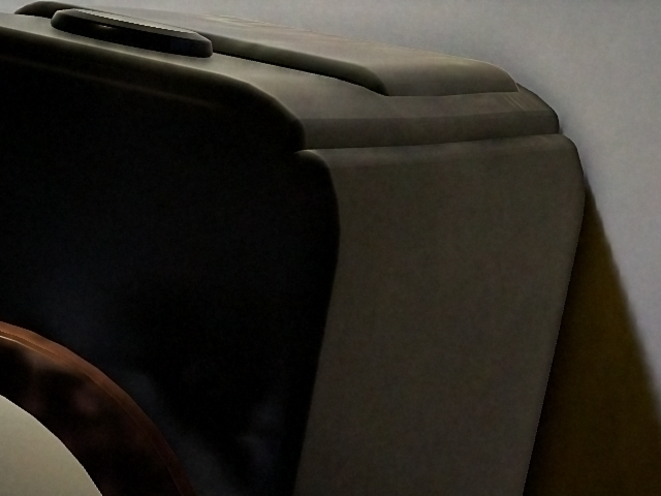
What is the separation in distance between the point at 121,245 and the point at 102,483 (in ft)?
0.130

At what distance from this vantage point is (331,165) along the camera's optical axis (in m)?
0.503

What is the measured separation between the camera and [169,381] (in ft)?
1.656

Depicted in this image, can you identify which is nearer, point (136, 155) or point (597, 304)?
point (136, 155)

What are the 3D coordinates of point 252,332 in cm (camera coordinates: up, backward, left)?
(-1.4, -49.9, 1.3)

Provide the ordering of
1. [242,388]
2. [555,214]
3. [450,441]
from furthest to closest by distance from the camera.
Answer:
[555,214], [450,441], [242,388]

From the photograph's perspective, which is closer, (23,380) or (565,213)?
(23,380)

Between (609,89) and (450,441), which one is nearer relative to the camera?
(450,441)

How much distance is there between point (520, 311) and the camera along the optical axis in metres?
0.626

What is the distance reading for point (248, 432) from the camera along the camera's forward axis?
0.500 m

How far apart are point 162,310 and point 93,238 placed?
0.017m

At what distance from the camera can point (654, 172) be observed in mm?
653

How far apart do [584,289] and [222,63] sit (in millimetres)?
147

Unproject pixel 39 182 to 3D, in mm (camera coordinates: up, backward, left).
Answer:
(11, -510, 49)

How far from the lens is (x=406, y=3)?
670 millimetres

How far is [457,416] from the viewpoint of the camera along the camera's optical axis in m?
0.598

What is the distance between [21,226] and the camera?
1.679ft

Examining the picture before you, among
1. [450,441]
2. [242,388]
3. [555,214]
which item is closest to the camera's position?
[242,388]

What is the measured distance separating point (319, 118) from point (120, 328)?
0.049m

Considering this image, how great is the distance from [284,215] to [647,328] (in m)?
0.177

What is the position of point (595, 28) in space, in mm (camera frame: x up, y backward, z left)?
(48, -656, -57)

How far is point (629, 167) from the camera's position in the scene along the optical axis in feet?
2.149
